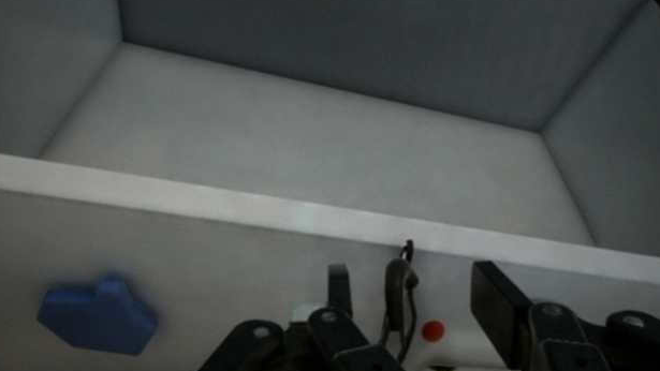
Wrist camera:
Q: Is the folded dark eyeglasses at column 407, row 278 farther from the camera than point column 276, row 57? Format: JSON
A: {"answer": false}
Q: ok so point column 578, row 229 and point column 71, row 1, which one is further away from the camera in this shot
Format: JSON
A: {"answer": "point column 578, row 229"}
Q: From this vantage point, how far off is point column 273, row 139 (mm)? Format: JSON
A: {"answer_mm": 379}
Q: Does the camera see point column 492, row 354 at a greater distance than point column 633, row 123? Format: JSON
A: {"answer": false}
